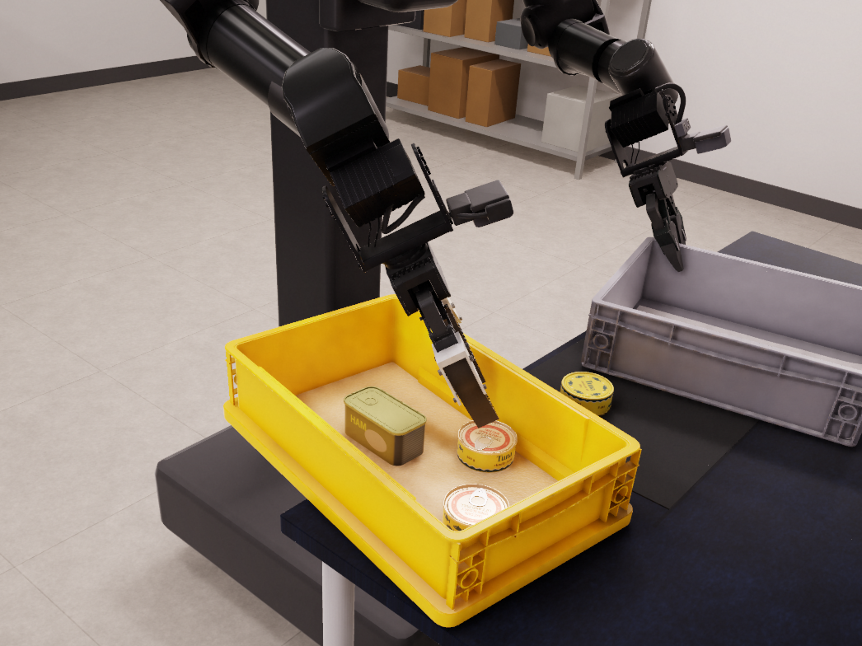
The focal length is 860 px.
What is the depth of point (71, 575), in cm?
191.2
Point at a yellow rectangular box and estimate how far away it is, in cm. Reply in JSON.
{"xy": [585, 455], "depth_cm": 100.4}
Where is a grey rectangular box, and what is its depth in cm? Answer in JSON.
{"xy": [854, 338], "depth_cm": 136.2}
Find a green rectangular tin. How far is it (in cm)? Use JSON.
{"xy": [400, 429], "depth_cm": 103.4}
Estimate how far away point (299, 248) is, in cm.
166.0
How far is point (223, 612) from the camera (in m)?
1.850
